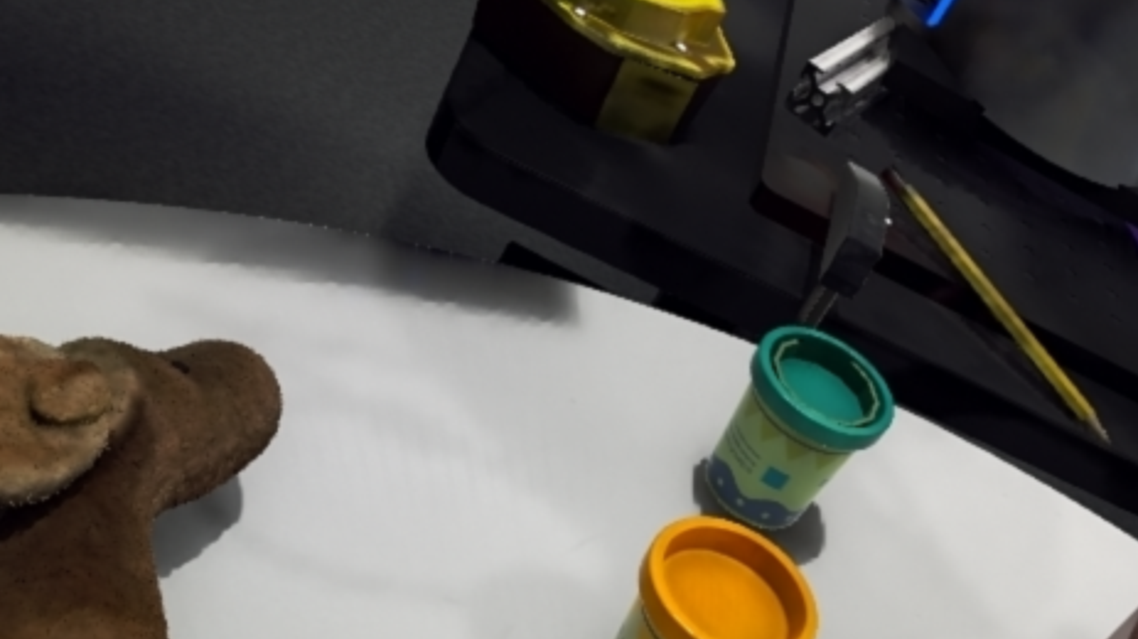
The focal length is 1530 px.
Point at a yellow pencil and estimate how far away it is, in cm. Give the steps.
Position in the image: (903, 192)
Endpoints: (885, 168), (1109, 444)
Size in pixels = √((1109 - 885)² + (444 - 168)²) = 355 px
Physical size ≈ 15.2 cm
Distance from the camera = focal length · physical size / size in pixels = 1530 · 15.2 / 355 = 65.5 cm
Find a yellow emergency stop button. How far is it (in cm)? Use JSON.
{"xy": [620, 23], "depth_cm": 61.1}
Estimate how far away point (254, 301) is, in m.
0.48
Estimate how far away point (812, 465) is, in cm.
49.8
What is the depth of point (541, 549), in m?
0.47
